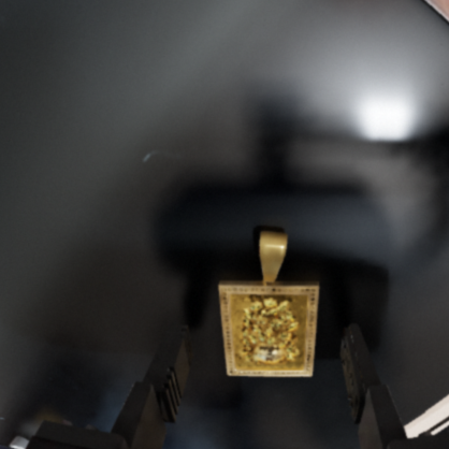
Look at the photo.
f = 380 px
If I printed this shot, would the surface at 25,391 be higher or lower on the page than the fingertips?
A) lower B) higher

A) lower

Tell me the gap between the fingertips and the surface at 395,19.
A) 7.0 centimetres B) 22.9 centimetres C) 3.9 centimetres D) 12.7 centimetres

D) 12.7 centimetres

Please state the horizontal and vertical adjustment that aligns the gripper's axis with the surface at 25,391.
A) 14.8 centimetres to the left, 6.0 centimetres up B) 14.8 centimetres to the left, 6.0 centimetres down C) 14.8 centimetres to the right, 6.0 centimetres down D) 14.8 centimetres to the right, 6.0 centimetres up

B) 14.8 centimetres to the left, 6.0 centimetres down

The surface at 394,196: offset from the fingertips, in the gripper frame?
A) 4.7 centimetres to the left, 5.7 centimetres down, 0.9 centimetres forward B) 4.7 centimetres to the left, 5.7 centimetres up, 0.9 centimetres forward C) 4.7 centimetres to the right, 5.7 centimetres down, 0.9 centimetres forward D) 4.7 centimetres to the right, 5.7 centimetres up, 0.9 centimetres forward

D) 4.7 centimetres to the right, 5.7 centimetres up, 0.9 centimetres forward

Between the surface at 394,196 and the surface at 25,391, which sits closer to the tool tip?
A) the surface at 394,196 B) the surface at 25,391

A) the surface at 394,196

